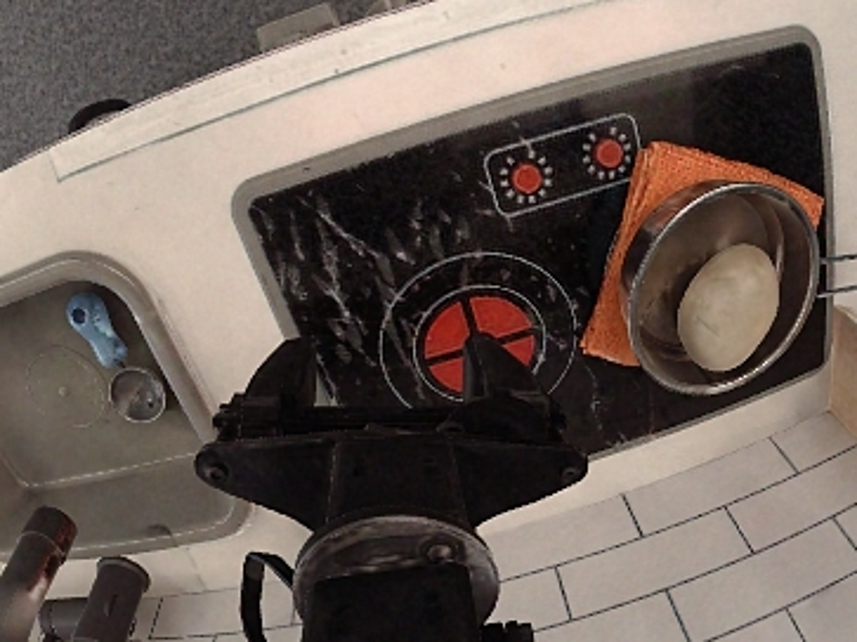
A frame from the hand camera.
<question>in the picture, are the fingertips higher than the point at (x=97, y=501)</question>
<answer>yes</answer>
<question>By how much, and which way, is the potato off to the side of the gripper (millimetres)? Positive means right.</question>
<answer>146</answer>
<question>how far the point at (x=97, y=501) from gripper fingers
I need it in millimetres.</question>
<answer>275</answer>
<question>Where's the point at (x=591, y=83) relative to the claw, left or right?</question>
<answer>right</answer>
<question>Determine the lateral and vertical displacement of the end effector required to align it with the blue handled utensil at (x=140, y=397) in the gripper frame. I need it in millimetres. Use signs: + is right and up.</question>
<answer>(-152, -82)</answer>
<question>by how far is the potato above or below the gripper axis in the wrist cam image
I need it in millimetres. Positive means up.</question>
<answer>9</answer>
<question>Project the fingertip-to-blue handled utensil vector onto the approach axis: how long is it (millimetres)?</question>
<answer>131</answer>
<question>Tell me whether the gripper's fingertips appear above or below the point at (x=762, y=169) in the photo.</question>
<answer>below</answer>
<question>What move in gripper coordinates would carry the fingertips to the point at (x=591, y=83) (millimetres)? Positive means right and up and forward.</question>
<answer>(82, 101, 46)</answer>
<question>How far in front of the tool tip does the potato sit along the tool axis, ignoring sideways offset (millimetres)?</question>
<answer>16</answer>
